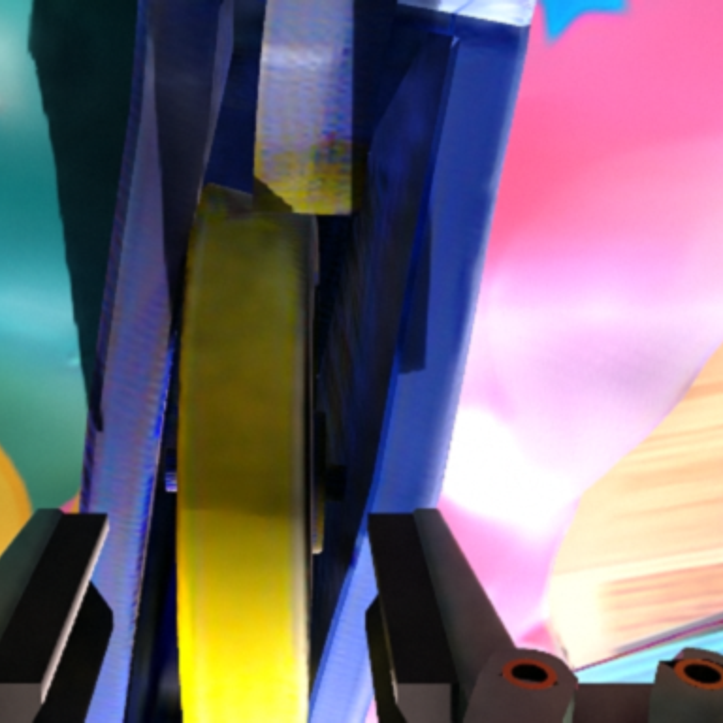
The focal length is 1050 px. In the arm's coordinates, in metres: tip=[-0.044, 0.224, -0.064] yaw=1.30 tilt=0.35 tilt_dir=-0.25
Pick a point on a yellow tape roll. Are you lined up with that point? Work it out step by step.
Yellow tape roll: at (260, 277)
Where the gripper would land: (244, 441)
Offset right in the image ≈ 0.004 m
Offset up in the image ≈ 0.043 m
Image right, in the arm's axes = (cos(yaw), sin(yaw)) = (cos(1.30), sin(1.30)) = (0.267, 0.964)
Image up, in the arm's axes = (-sin(yaw), cos(yaw)) = (-0.964, 0.267)
Move = offset right * image right + offset up * image up = 0.004 * (0.267, 0.964) + 0.043 * (-0.964, 0.267) = (-0.040, 0.015) m
Goal = tip + move = (-0.044, 0.224) + (-0.040, 0.015) = (-0.084, 0.239) m
Distance to move = sqrt((-0.040)^2 + 0.015^2) = 0.043 m
Lined up (within 0.02 m)? 0.043 >= 0.02, so no
